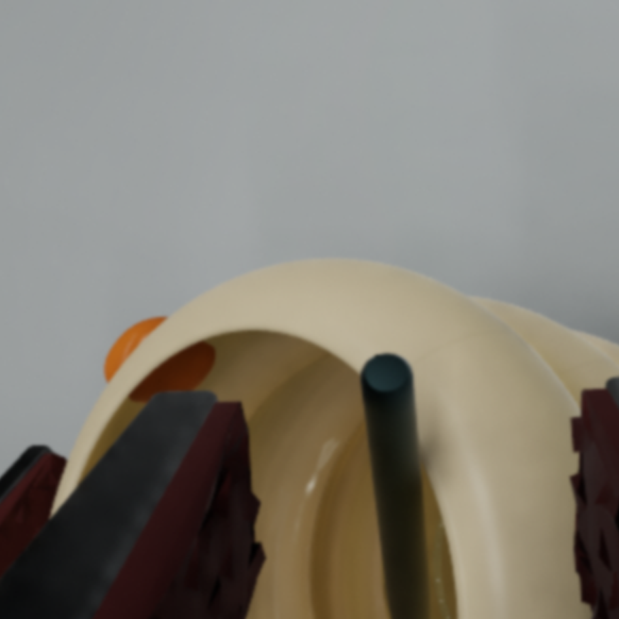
- how far is the thin dark rod in front of gripper along the direction its pointing
(in cm) Roughly is fine.
- 1 centimetre.
